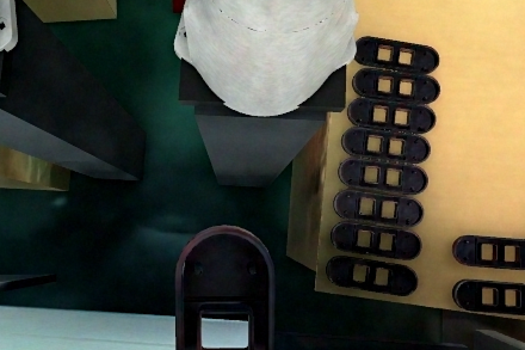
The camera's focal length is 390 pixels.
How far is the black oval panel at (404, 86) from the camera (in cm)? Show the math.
Real size ≈ 14.3 cm
Edges: (352, 80), (440, 91)
Size in pixels = sqrt((440 - 352)^2 + (91 - 80)^2) = 89 px
Distance from the camera = focal length * real size / size in pixels = 390 * 14.3 / 89 = 62.7 cm
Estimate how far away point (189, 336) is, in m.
0.194
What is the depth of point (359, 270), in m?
0.610
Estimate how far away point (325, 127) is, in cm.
71.3
